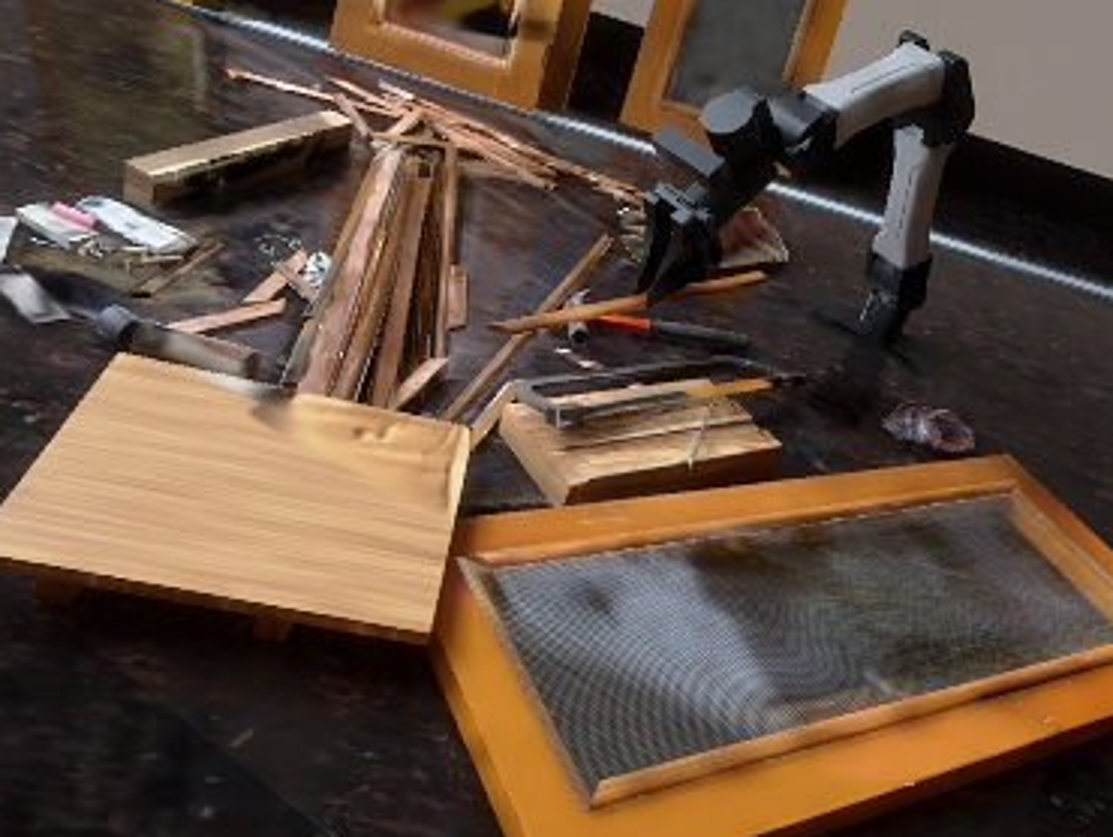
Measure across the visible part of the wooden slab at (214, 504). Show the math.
Actual size ≈ 33.0 cm
Edges: (33, 466), (447, 554)
Apparent size = sqrt((447 - 33)^2 + (554 - 466)^2) = 423 px
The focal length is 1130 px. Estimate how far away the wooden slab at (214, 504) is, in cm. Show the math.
Distance from the camera = focal length * actual size / apparent size = 1130 * 33.0 / 423 = 88.2 cm
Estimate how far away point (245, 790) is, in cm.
77.5
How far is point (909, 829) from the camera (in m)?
0.913
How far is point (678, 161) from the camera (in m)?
1.179
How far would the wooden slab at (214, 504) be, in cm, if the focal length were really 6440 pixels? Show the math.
Distance from the camera = focal length * actual size / apparent size = 6440 * 33.0 / 423 = 502.4 cm
